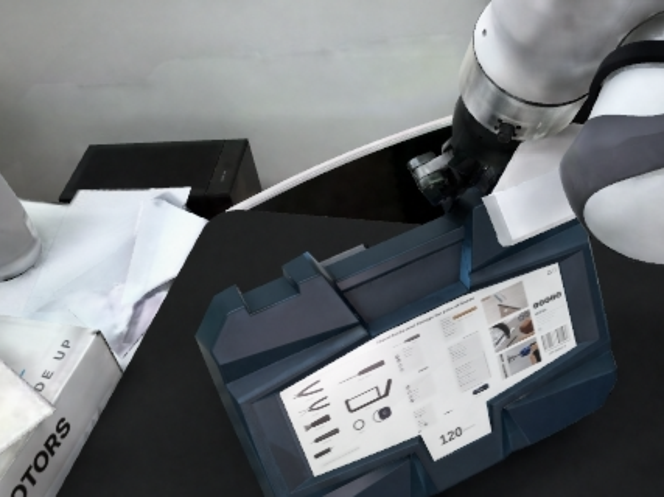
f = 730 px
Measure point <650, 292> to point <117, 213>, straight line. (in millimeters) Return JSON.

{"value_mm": 849}

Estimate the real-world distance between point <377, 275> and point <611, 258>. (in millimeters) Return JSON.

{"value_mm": 487}

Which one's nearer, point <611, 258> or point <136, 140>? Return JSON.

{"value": "point <611, 258>"}

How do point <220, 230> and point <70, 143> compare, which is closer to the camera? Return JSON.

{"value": "point <220, 230>"}

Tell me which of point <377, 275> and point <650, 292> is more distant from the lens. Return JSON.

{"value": "point <650, 292>"}

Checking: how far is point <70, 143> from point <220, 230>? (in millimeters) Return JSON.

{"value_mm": 1110}

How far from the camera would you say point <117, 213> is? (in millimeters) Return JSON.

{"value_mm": 1260}

